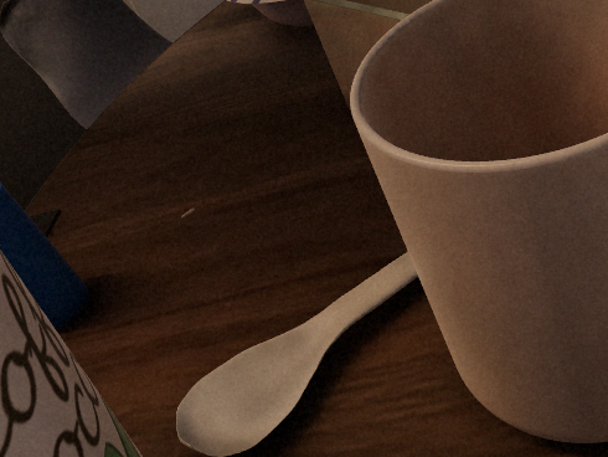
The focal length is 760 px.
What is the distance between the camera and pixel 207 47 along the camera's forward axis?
0.475 meters

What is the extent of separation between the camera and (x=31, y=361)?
16.1cm

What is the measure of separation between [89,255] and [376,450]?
0.183 metres

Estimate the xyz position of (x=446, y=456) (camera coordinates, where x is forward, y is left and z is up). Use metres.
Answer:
(0.213, -0.040, -0.064)

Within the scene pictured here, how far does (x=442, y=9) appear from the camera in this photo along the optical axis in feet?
0.620

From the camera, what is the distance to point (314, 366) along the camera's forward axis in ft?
0.803

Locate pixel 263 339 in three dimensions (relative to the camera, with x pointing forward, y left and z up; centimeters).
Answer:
(27.4, 1.4, -3.9)

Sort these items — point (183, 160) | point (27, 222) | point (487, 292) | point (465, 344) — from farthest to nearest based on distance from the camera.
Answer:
point (183, 160) → point (27, 222) → point (465, 344) → point (487, 292)

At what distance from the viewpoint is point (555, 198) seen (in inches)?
5.32

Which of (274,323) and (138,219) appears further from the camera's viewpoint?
(138,219)

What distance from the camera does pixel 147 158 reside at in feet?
1.314

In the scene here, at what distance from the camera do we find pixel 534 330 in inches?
6.42

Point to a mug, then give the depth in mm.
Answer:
(506, 216), 141 mm

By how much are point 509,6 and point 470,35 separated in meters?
0.012

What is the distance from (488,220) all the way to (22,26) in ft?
5.633

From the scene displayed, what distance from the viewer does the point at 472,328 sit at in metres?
0.176

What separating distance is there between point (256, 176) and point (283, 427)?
13.9 cm

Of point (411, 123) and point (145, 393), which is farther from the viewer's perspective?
point (145, 393)

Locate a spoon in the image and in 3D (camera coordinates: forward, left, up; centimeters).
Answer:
(220, 409), at (25.1, 2.6, -5.8)
